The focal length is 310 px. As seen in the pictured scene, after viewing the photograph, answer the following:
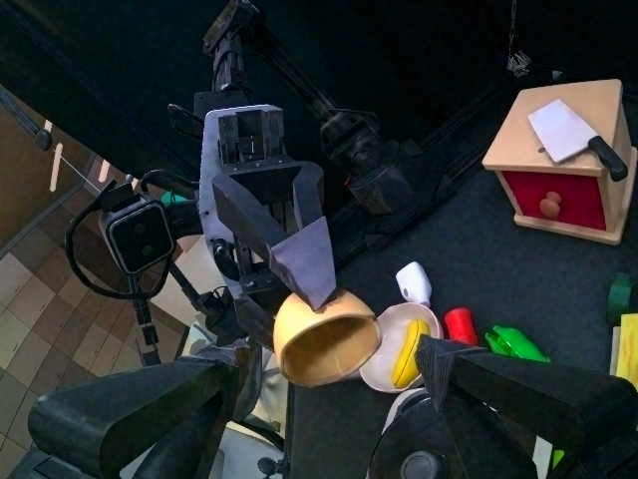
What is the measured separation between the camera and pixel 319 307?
0.328ft

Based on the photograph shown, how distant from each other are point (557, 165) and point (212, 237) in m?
0.297

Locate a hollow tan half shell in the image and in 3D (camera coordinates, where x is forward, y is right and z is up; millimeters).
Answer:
(307,353), at (130, -5, -51)

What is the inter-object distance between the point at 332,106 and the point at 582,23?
0.455m

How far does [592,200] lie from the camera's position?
0.213 metres

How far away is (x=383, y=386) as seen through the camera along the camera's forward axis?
0.340 m

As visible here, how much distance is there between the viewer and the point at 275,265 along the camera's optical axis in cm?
11.3

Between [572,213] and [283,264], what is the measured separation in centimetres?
32.2

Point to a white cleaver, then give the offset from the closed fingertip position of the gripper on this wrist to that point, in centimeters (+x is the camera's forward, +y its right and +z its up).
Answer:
[559, 144], offset (10.5, 22.0, 13.0)

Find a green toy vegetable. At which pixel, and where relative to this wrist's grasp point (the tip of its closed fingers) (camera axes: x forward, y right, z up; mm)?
(532, 351), offset (110, 190, -62)

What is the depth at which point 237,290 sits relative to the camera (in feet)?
0.751

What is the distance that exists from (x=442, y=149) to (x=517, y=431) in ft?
1.826

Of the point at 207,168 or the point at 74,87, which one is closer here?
the point at 207,168

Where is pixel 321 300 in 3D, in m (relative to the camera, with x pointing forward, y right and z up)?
(0.102, 0.001, -0.021)

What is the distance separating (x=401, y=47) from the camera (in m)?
0.530

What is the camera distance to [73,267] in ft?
0.513

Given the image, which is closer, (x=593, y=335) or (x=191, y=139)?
(x=593, y=335)

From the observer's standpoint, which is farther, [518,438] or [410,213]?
[410,213]

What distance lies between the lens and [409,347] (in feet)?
1.047

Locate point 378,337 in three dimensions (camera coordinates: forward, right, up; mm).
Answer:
(116, 24, -39)
